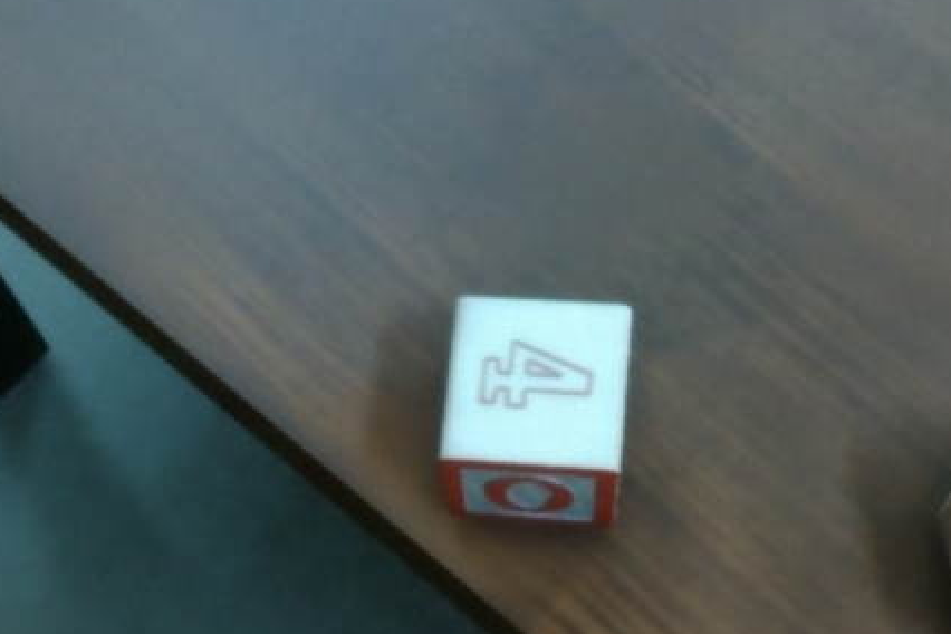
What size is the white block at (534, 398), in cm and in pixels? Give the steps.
Physical span ≈ 4.1 cm
Edges: (525, 522), (542, 299)
Apparent span = √((542 - 525)² + (522 - 299)²) = 224 px
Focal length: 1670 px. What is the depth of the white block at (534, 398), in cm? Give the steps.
Distance from the camera = focal length · physical span / apparent span = 1670 · 4.1 / 224 = 30.6 cm
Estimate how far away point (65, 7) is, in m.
0.353
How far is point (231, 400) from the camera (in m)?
0.331
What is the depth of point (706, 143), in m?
0.322
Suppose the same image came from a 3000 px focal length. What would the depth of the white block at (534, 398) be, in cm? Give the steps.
Distance from the camera = focal length · physical span / apparent span = 3000 · 4.1 / 224 = 54.9 cm
